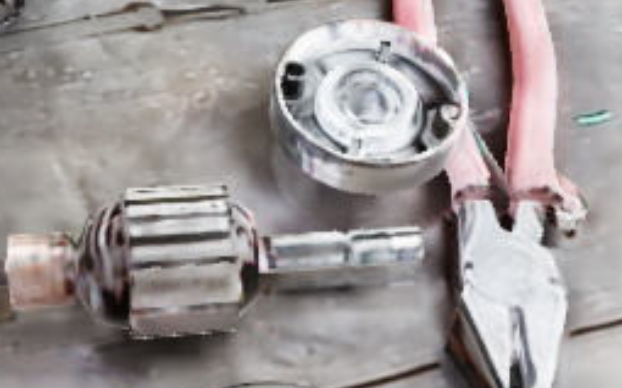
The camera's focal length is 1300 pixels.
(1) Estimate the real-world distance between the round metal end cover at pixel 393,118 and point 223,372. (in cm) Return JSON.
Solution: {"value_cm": 9}
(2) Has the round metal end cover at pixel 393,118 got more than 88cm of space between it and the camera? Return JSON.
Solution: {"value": false}
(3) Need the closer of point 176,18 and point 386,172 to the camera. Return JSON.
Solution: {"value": "point 386,172"}
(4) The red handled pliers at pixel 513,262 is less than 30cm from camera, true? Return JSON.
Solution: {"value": false}
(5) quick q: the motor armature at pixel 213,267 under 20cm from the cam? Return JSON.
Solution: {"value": false}
